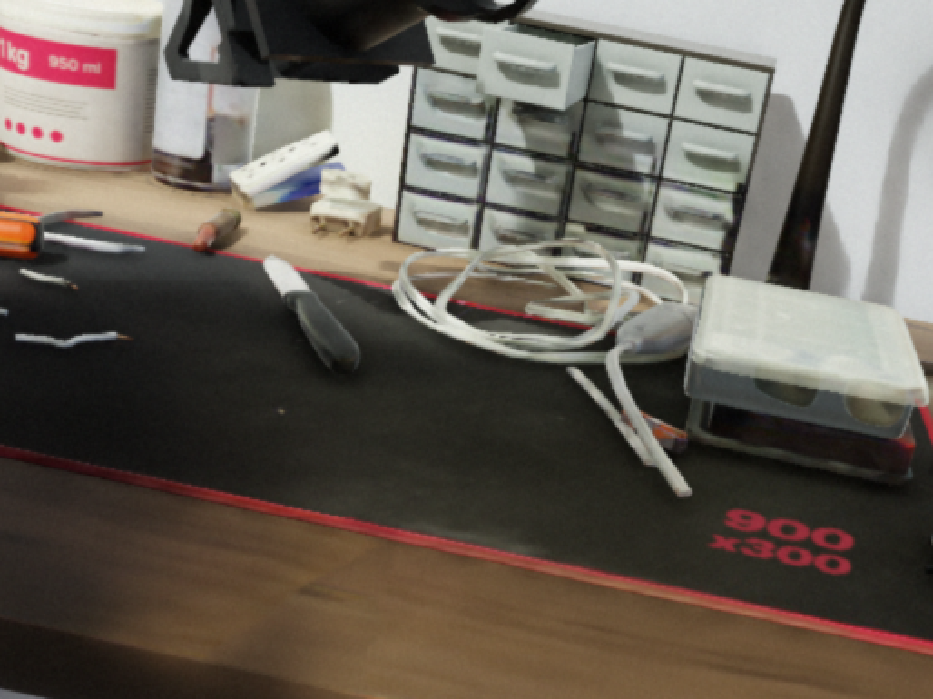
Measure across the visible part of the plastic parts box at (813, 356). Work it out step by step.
Physical span ≈ 10.8 cm
Edge pixels: (693, 333), (925, 379)
Apparent span = √((925 − 693)² + (379 − 333)²) = 237 px
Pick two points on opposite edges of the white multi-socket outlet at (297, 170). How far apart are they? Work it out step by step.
Physical span ≈ 7.4 cm
Edge pixels: (234, 197), (337, 155)
Apparent span = √((337 − 234)² + (197 − 155)²) = 111 px
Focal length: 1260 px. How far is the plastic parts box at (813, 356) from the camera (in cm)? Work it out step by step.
Depth = focal length × physical span ÷ apparent span = 1260 × 10.8 ÷ 237 = 57.4 cm
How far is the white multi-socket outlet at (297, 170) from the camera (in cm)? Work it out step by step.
Depth = focal length × physical span ÷ apparent span = 1260 × 7.4 ÷ 111 = 84.0 cm
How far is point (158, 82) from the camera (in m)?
0.845
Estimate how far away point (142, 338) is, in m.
0.581
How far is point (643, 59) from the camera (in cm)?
77.4
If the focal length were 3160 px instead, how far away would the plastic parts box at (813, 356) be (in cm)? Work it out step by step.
Depth = focal length × physical span ÷ apparent span = 3160 × 10.8 ÷ 237 = 144.0 cm
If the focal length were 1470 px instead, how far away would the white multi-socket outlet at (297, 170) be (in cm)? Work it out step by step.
Depth = focal length × physical span ÷ apparent span = 1470 × 7.4 ÷ 111 = 98.0 cm
